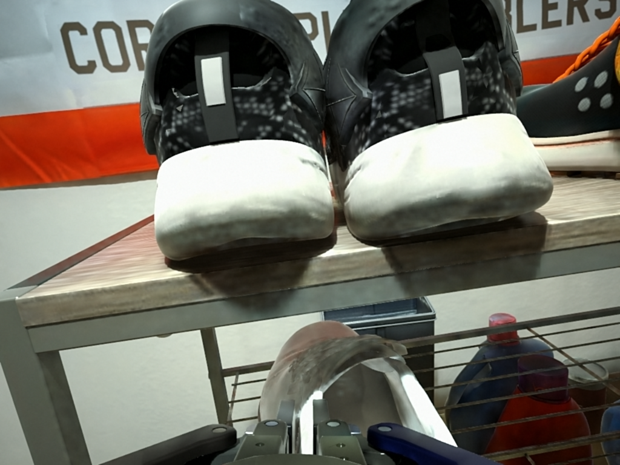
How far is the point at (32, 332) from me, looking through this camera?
about 150mm
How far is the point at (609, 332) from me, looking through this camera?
about 951mm
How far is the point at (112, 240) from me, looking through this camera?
about 245mm
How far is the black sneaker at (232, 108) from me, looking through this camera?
about 138mm
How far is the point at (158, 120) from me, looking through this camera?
about 148mm
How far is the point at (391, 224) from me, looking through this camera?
about 144mm
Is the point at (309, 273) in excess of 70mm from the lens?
yes
